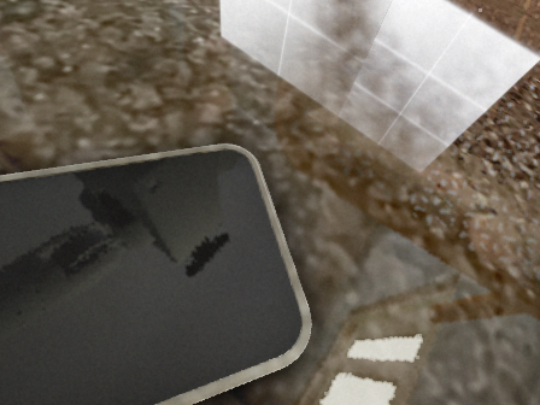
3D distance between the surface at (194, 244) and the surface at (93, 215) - 3 centimeters.
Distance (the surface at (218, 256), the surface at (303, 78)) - 10 centimeters.
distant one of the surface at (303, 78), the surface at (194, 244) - The surface at (303, 78).
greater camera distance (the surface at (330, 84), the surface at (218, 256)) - The surface at (330, 84).
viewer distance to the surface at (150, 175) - 10 centimeters.
